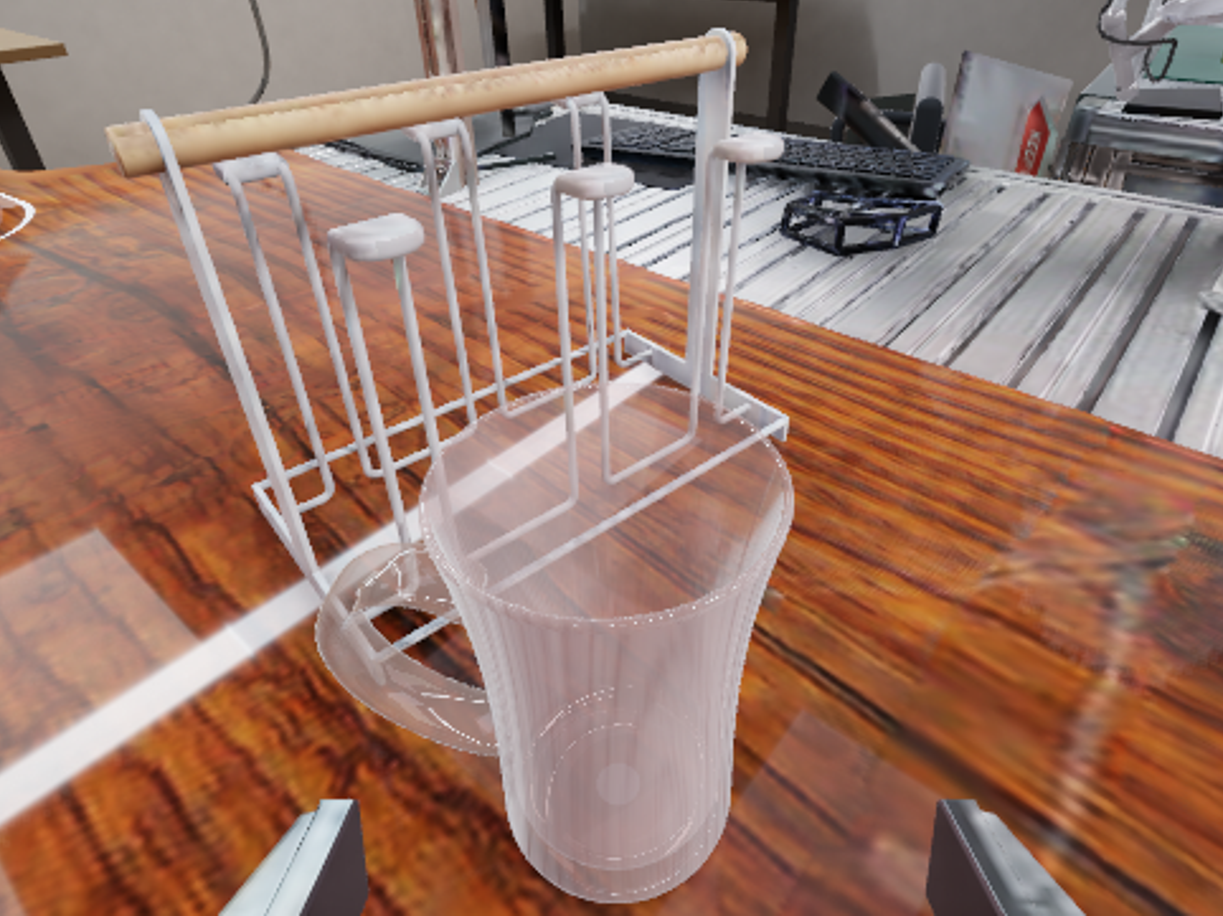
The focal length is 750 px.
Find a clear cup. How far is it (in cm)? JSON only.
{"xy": [666, 546], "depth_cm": 22.4}
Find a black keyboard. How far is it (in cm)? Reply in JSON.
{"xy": [800, 161], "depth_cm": 76.0}
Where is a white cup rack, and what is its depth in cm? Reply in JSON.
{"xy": [181, 140], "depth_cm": 21.7}
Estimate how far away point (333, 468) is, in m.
0.388
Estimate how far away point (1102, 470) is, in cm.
37.6
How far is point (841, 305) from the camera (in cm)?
53.5
